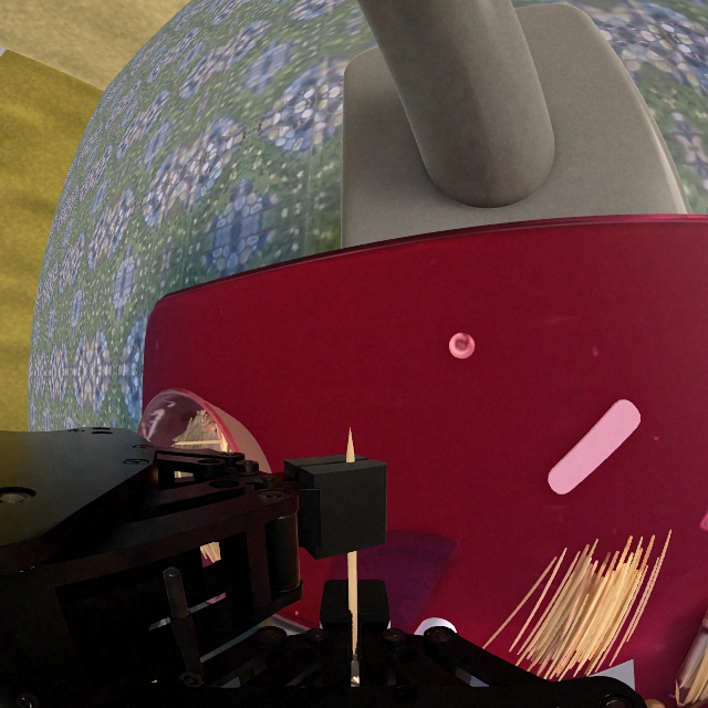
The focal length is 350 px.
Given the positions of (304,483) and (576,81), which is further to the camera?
(576,81)

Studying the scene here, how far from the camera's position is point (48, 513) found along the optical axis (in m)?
0.02

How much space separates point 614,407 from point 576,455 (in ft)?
0.08

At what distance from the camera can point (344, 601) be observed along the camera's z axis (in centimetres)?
7.5

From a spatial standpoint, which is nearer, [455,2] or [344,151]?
[455,2]

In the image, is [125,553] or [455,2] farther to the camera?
[455,2]

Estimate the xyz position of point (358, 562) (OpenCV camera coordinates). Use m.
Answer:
(0.003, 0.111, 0.165)

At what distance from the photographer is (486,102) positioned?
0.28 m

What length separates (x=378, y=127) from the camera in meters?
0.45

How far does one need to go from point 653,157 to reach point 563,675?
483 millimetres

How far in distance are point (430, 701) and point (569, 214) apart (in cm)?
41.3

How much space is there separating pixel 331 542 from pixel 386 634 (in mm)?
28

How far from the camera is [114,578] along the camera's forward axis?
3.3 cm

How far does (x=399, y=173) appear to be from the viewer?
1.397 ft

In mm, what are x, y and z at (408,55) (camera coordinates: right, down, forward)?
(57, -308, 270)

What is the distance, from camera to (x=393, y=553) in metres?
0.16

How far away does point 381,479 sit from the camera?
0.229 feet
